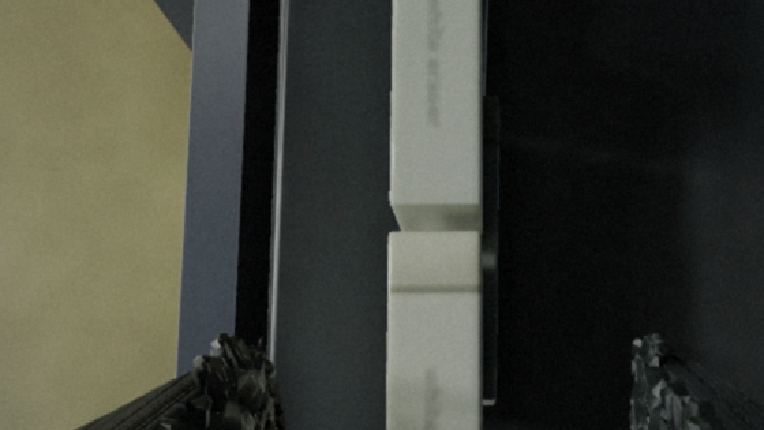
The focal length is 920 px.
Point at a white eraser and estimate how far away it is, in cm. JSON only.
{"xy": [445, 418], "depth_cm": 10.2}
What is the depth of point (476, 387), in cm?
10.3
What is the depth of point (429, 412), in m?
0.102
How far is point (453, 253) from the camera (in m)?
0.105
